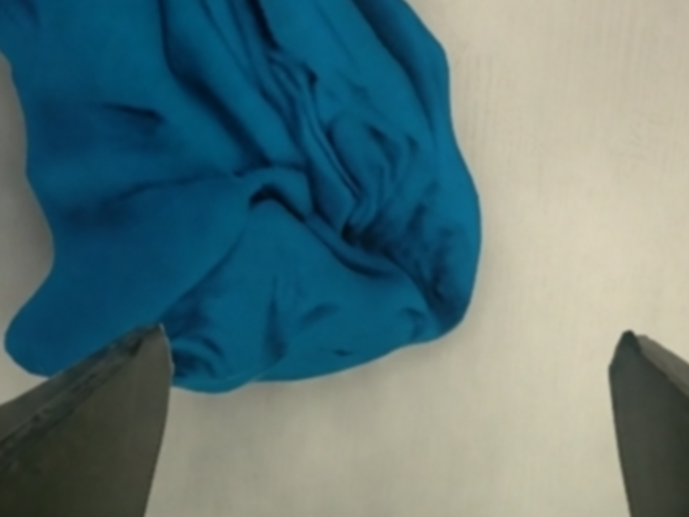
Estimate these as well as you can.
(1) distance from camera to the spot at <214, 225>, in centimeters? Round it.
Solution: 24 centimeters
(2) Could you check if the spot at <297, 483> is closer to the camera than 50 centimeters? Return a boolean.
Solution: True
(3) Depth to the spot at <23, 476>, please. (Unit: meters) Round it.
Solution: 0.09 meters
